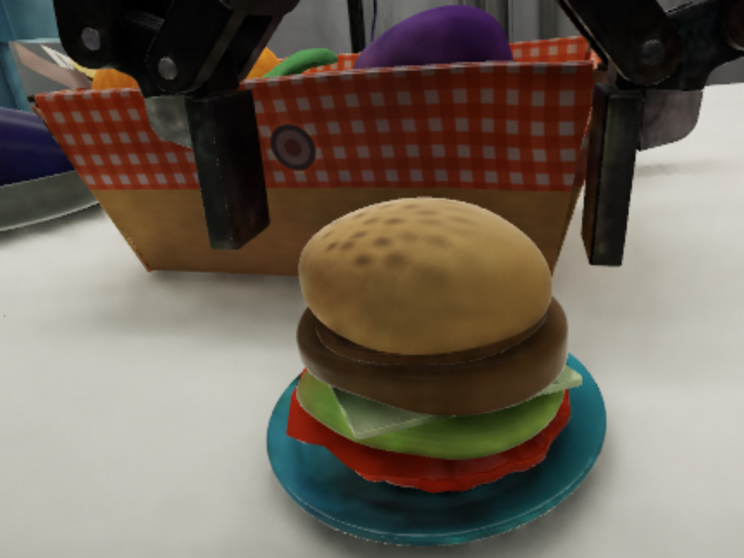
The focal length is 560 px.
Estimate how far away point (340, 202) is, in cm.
24.7
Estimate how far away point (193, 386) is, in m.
0.203
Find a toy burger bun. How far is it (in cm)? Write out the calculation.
Position in the image: (384, 274)
Edge pixels: (300, 276), (551, 276)
Apparent size = 551 - 300 = 251 px
True size ~ 6.0 cm
Distance from the camera = focal length * true size / apparent size = 560 * 6.0 / 251 = 13.4 cm
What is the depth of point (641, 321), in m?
0.221
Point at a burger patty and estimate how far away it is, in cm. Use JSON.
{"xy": [491, 372], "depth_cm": 12.5}
